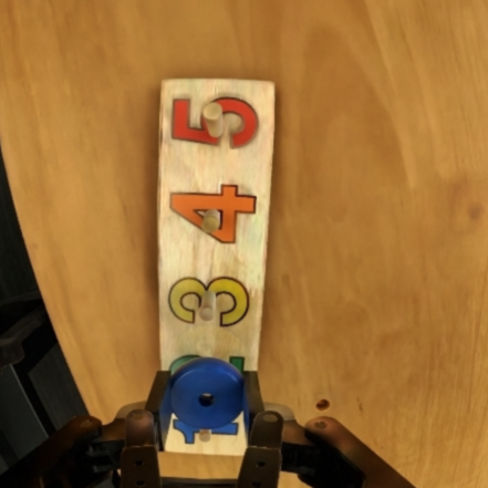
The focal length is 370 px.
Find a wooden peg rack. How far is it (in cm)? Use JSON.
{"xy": [239, 115], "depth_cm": 16.4}
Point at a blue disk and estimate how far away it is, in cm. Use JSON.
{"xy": [189, 411], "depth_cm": 17.1}
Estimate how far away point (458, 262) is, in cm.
19.3
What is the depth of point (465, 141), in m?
0.173
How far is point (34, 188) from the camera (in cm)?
18.8
